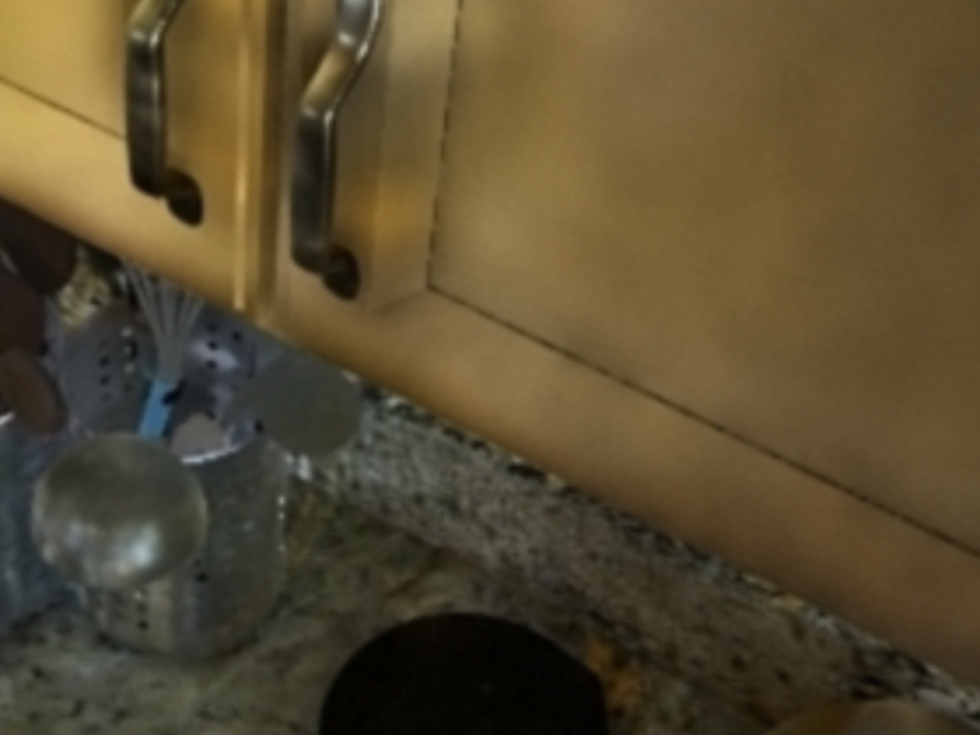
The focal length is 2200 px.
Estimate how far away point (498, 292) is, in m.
0.667
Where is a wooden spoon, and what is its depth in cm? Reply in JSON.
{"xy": [29, 400], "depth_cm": 107.7}
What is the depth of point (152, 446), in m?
1.034
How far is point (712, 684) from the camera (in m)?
1.248
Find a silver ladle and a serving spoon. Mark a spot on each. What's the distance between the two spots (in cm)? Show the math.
Silver ladle: at (106, 491), depth: about 100.8 cm
Serving spoon: at (302, 386), depth: about 103.7 cm
Gap in the image plane: about 10.0 cm
Depth gap = 103.7 - 100.8 = 2.9 cm
Total distance = sqrt(gap in the image plane^2 + depth gap^2) = sqrt(10.0^2 + 2.9^2) = 10.4 cm
